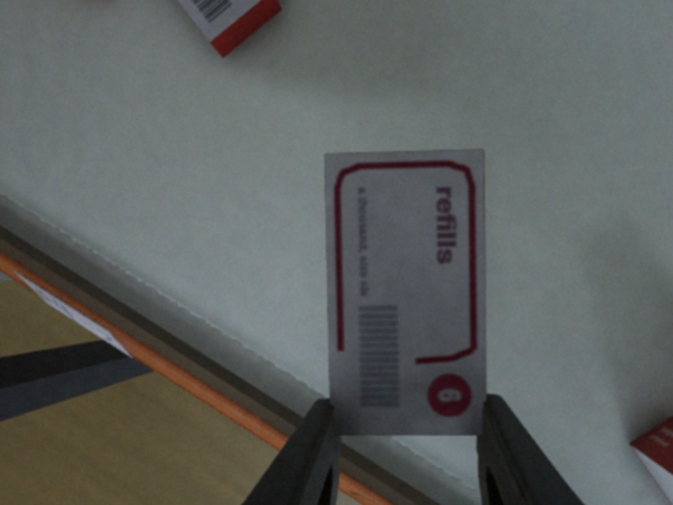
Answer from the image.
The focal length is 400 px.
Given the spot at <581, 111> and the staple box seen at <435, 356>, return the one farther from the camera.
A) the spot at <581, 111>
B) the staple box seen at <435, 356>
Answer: A
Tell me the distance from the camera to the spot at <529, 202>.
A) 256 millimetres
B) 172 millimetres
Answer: B
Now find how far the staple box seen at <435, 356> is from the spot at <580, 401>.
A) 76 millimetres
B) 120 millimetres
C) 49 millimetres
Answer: B
